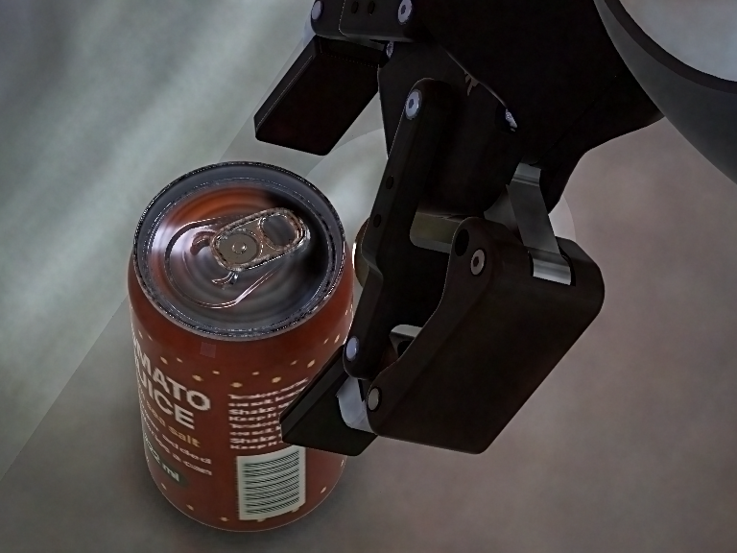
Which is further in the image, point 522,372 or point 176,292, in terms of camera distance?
point 176,292

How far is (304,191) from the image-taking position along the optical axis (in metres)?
0.644

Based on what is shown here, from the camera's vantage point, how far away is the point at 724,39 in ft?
1.102

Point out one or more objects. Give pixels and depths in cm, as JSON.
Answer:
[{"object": "red can", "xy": [228, 267], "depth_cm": 62.7}]

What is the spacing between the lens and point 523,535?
27.70 inches

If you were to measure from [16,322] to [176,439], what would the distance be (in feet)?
0.293

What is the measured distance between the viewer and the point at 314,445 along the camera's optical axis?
1.970 feet

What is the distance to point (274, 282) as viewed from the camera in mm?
627

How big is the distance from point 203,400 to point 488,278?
143 millimetres

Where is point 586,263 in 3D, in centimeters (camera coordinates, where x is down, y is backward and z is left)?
(-0.3, -52.8, -4.6)

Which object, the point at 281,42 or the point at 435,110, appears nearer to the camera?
the point at 435,110

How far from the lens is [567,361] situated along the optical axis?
0.737m

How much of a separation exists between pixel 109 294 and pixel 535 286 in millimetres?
251

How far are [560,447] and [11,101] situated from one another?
0.608 ft

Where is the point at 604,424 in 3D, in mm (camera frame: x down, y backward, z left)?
(42, -724, -67)

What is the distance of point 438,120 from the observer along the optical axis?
1.808 feet

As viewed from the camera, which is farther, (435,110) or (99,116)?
(99,116)

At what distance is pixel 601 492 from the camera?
711 millimetres
